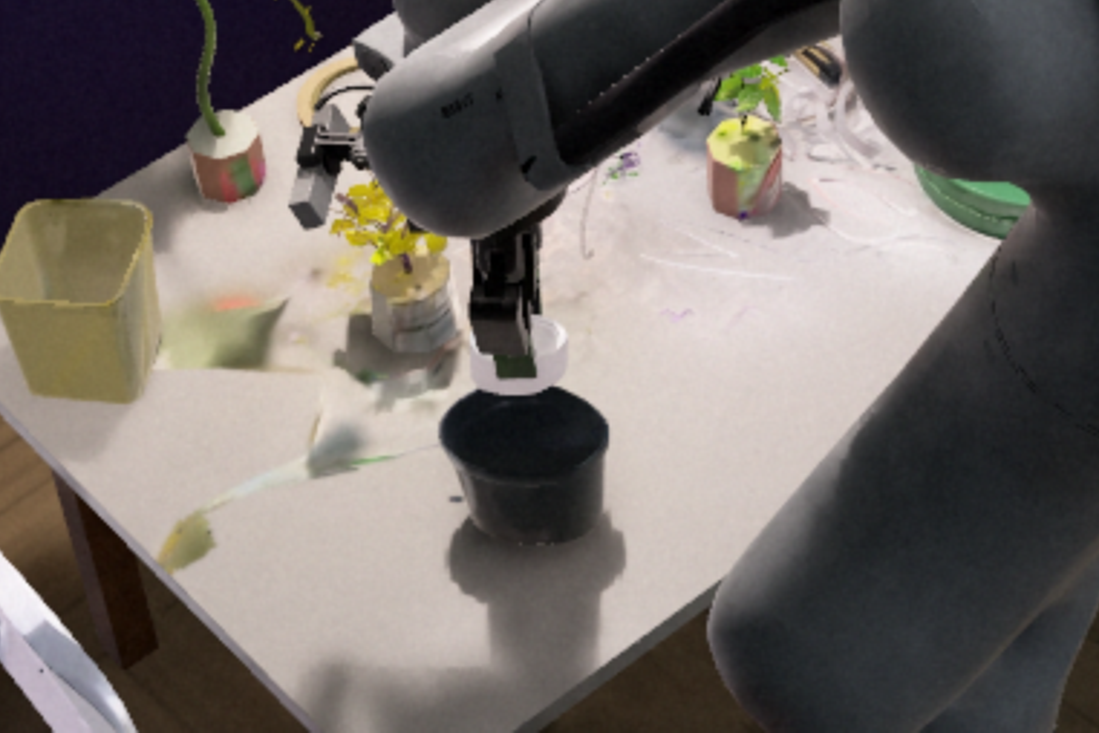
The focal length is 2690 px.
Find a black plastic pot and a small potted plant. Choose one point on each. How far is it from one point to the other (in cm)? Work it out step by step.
Black plastic pot: at (523, 445), depth ≈ 168.1 cm
Small potted plant: at (728, 165), depth ≈ 180.5 cm
Gap in the image plane ≈ 23.1 cm
Depth gap = 180.5 - 168.1 = 12.4 cm
Total distance = √(gap in the image plane² + depth gap²) = √(23.1² + 12.4²) = 26.2 cm
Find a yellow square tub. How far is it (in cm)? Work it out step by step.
Position in the image: (99, 295)
Edges: (74, 199), (74, 401)
Apparent span = 401 - 199 = 202 px
Physical span ≈ 13.3 cm
Depth = focal length · physical span / apparent span = 2690 · 13.3 / 202 = 177.1 cm
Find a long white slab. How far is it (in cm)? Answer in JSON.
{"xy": [47, 644], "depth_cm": 153.8}
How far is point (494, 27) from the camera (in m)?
1.272
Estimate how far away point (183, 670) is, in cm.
211.2
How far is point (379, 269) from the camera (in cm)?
177.4
